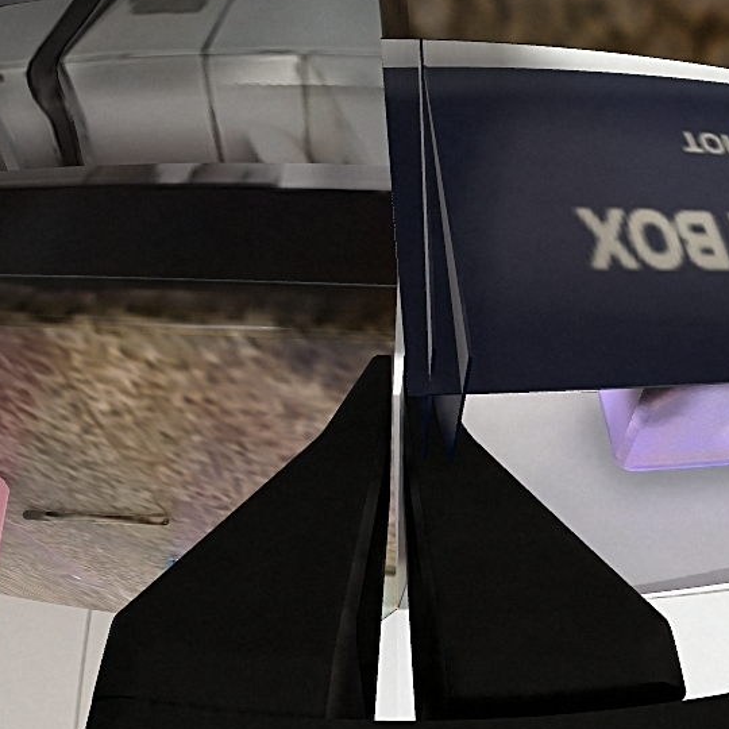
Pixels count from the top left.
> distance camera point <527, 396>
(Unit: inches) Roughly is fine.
Somewhere near 7in.
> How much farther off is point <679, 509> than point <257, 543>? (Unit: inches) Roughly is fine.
Point <679, 509> is farther by 4in.
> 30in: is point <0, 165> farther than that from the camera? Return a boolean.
False
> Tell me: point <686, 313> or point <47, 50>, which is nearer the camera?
Point <686, 313> is closer.
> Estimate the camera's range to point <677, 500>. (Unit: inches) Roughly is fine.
I'd say 6in.
